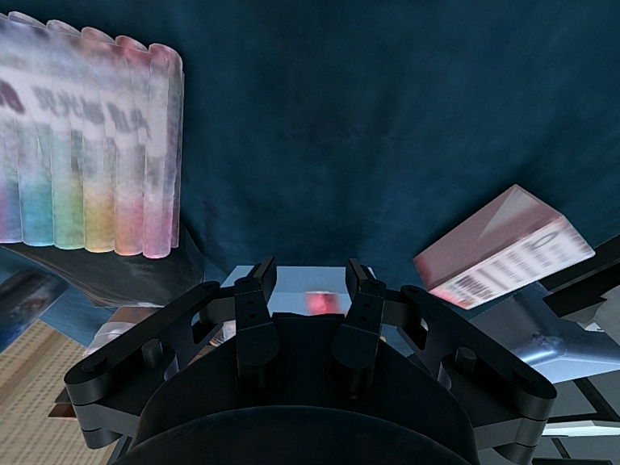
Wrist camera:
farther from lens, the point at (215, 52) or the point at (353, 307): point at (215, 52)
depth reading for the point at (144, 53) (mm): 96
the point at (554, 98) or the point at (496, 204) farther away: point at (496, 204)
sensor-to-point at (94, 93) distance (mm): 98
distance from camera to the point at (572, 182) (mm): 150
